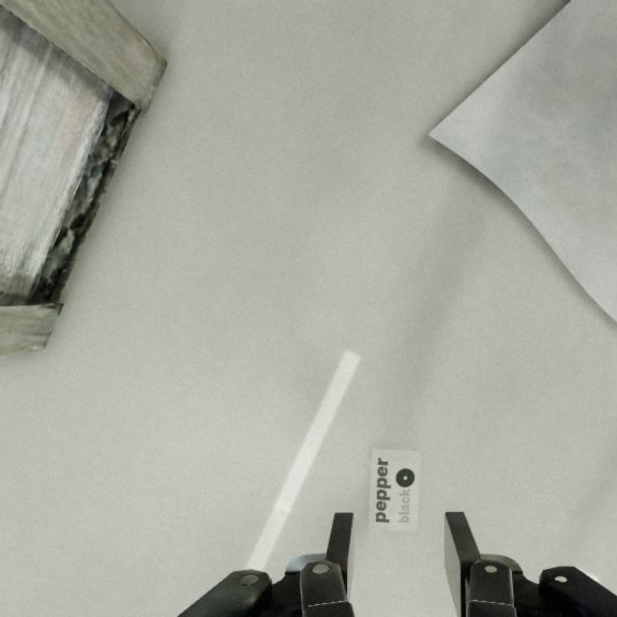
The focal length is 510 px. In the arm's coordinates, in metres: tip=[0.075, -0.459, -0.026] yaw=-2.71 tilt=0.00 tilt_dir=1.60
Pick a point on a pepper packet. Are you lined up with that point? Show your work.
Pepper packet: at (386, 515)
Where the gripper would land: (397, 496)
Offset right in the picture: about -0.006 m
Offset up in the picture: about -0.010 m
Picture right, in the arm's axes = (cos(yaw), sin(yaw)) = (cos(-2.71), sin(-2.71)) = (-0.908, -0.418)
Picture up, in the arm's axes = (-sin(yaw), cos(yaw)) = (0.418, -0.908)
Move = offset right * picture right + offset up * picture up = -0.006 * (-0.908, -0.418) + (-0.010) * (0.418, -0.908) = (0.001, 0.012) m
Goal = tip + move = (0.075, -0.459) + (0.001, 0.012) = (0.076, -0.447) m
Length of the move = sqrt(0.001^2 + 0.012^2) = 0.012 m
Lined up (within 0.02 m)? 0.012 < 0.02, so yes
